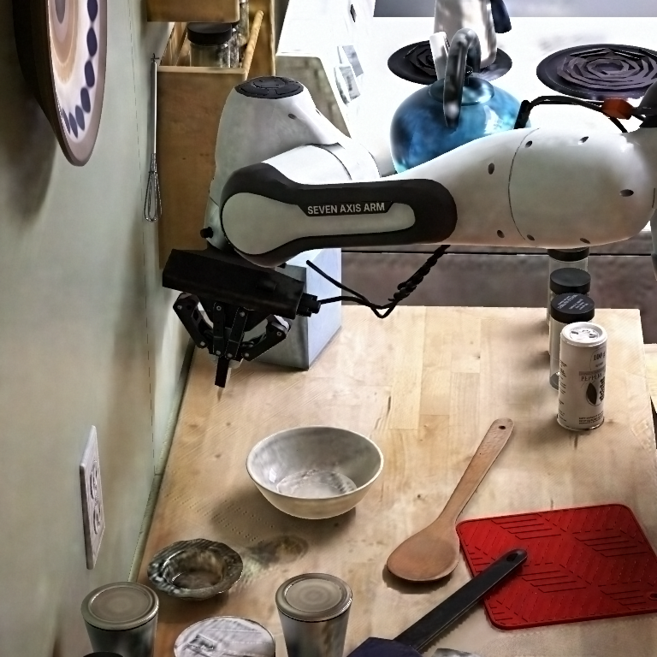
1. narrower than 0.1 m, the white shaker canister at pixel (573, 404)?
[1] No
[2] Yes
2
